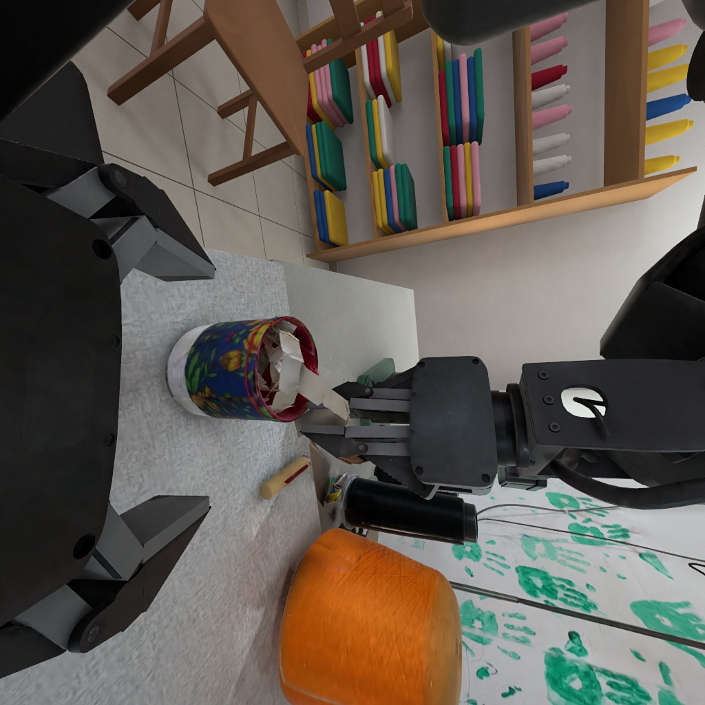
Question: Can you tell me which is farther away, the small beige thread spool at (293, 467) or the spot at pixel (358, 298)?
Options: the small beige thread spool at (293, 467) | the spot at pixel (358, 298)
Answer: the spot at pixel (358, 298)

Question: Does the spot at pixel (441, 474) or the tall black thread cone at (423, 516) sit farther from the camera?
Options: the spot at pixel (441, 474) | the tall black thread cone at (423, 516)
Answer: the tall black thread cone at (423, 516)

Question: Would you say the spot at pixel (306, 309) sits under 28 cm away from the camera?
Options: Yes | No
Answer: No

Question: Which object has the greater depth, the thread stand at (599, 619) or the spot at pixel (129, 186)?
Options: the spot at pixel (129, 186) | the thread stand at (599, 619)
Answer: the thread stand at (599, 619)

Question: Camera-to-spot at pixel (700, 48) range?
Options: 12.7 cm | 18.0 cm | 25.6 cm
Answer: 25.6 cm

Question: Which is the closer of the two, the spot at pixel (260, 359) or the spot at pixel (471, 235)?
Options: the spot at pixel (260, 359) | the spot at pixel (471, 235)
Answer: the spot at pixel (260, 359)

